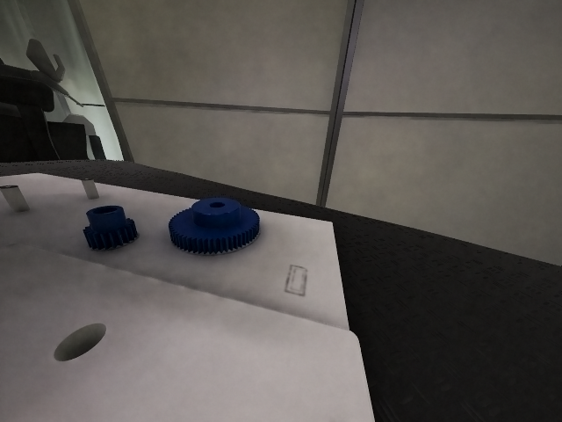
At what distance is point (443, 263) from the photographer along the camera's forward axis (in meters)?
0.125

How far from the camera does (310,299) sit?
0.255ft

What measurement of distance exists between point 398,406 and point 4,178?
39.5cm

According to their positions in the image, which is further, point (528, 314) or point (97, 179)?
point (97, 179)

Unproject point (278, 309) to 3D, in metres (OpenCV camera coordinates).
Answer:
(-0.001, 0.042, 0.072)

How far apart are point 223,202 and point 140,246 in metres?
0.056

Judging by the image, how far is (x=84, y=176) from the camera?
9.79 inches

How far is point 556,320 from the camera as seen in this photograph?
0.087 meters

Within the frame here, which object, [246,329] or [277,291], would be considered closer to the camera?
[246,329]

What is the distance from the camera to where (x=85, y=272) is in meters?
0.064

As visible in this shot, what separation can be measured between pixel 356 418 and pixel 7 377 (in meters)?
0.077

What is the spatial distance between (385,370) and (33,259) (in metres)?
0.145

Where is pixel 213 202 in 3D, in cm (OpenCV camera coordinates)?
(-5.0, -0.6, 12.5)

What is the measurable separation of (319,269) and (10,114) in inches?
78.02

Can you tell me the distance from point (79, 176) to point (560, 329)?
47.9 cm

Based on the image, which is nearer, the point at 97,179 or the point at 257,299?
the point at 257,299

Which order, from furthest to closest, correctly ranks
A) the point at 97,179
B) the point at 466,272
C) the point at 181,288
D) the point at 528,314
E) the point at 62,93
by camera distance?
the point at 62,93 > the point at 97,179 > the point at 466,272 > the point at 528,314 > the point at 181,288

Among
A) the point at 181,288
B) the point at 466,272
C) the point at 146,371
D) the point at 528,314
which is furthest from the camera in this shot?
the point at 466,272

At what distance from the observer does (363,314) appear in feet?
0.264

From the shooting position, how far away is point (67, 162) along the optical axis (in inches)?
11.91

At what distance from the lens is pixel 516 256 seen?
0.141 metres

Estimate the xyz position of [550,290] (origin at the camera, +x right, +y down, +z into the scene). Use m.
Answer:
(0.174, 0.051, 0.107)

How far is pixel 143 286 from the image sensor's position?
2.41 inches
